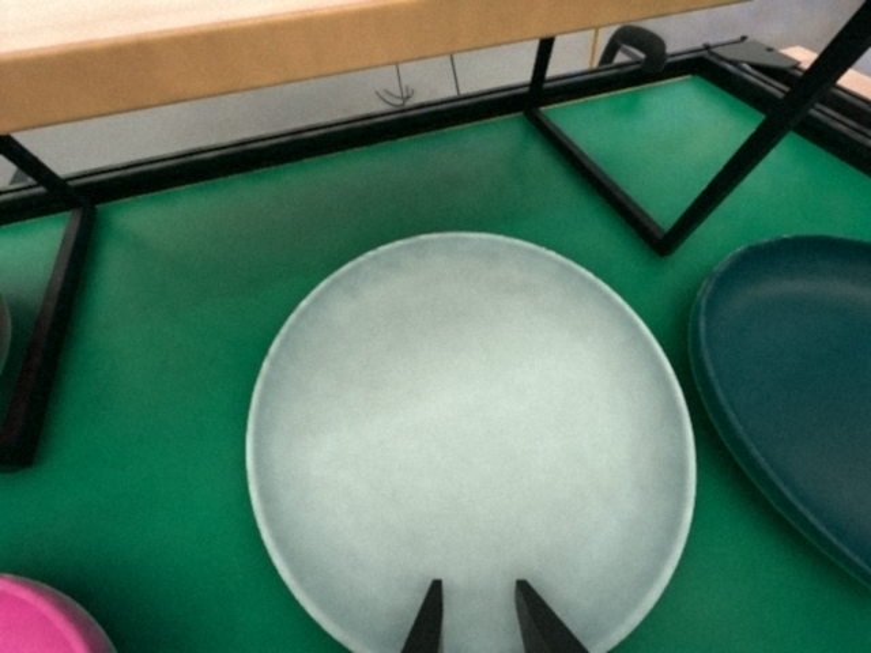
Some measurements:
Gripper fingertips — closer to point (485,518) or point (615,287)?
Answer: closer: point (485,518)
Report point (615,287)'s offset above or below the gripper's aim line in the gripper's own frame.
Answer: Up 94 mm.
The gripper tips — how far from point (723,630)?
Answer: Approximately 110 mm.
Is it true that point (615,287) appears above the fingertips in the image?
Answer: Yes.
